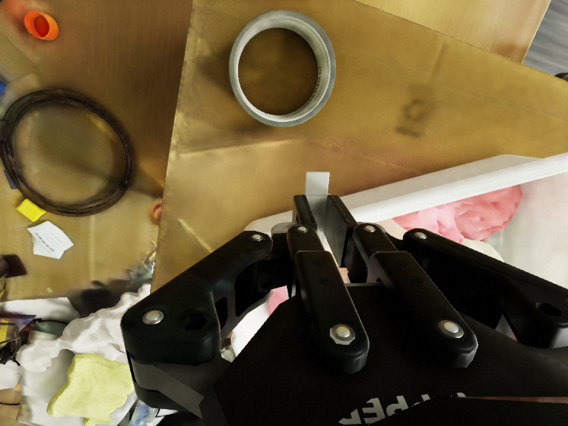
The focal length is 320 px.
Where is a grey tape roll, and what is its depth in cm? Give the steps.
Position in the image: (288, 15)
Opposite edges: (228, 68), (335, 68)
Span in the image = 335 - 228 = 107 px
Physical span ≈ 8.7 cm
Depth = focal length · physical span / span in the image = 320 · 8.7 / 107 = 26.0 cm
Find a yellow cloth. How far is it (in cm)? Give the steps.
Position in the image: (103, 379)
Opposite edges: (67, 378), (119, 407)
Span in the image = √((119 - 67)² + (407 - 378)²) = 60 px
Physical span ≈ 12.8 cm
Depth = focal length · physical span / span in the image = 320 · 12.8 / 60 = 68.3 cm
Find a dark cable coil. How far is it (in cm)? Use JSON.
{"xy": [14, 184], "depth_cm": 56.6}
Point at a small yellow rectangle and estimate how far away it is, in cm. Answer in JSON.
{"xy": [32, 208], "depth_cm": 57.6}
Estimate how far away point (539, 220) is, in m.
0.345
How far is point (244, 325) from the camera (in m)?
0.288
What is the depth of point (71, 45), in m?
0.495
